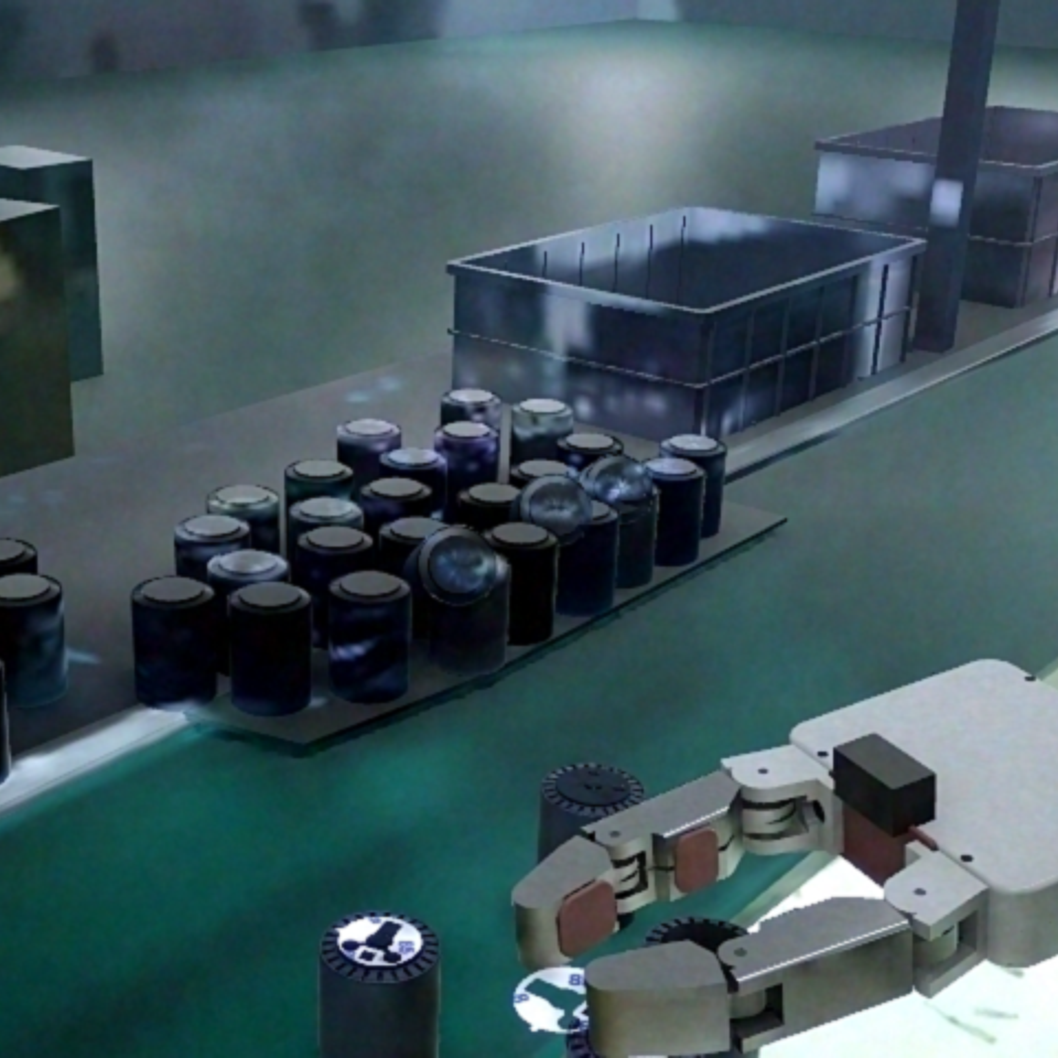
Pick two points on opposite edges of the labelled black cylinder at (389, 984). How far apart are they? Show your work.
Real size ≈ 6.0 cm
Edge pixels: (317, 984), (440, 984)
Apparent size = 440 - 317 = 123 px
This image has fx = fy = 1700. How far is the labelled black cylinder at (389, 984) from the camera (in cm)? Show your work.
Depth = focal length * real size / apparent size = 1700 * 6.0 / 123 = 82.9 cm
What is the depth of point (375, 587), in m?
1.22
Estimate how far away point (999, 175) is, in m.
2.34
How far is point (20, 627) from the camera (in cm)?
119.8
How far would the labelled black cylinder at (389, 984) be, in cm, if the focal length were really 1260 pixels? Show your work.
Depth = focal length * real size / apparent size = 1260 * 6.0 / 123 = 61.5 cm
